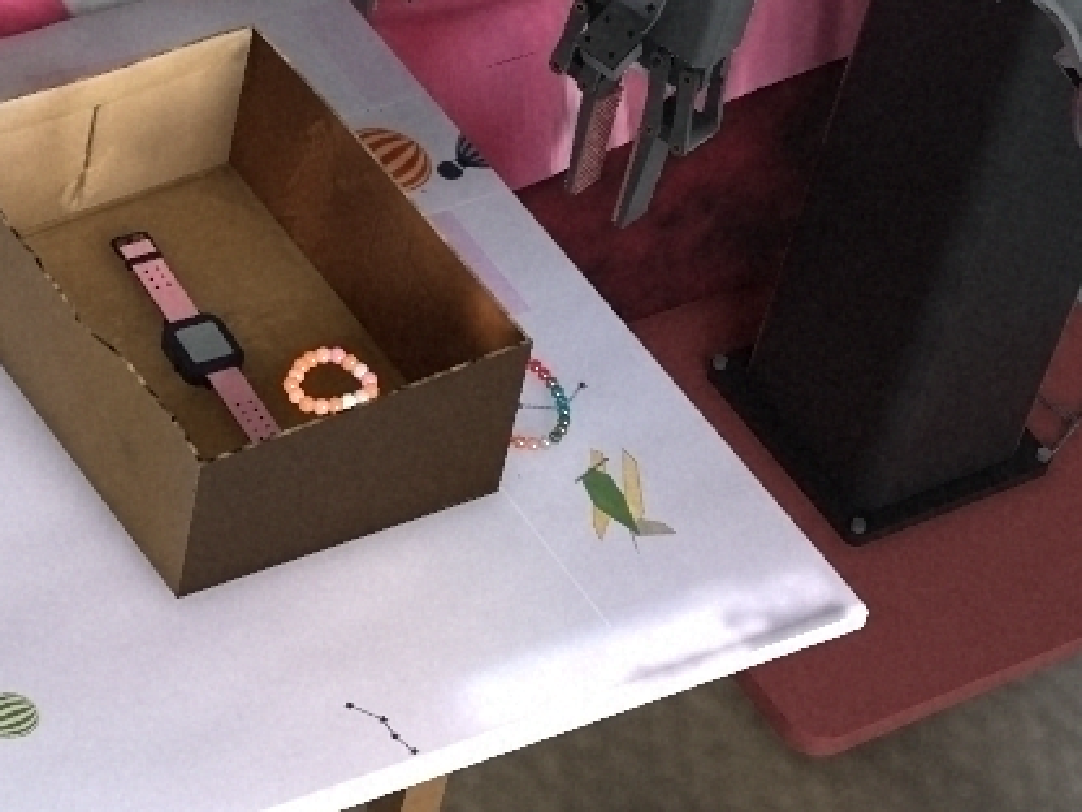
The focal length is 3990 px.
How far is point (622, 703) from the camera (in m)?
2.24
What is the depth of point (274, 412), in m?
2.33
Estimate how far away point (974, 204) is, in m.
2.69
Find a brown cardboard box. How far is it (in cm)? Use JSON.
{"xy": [170, 157], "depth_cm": 244.4}
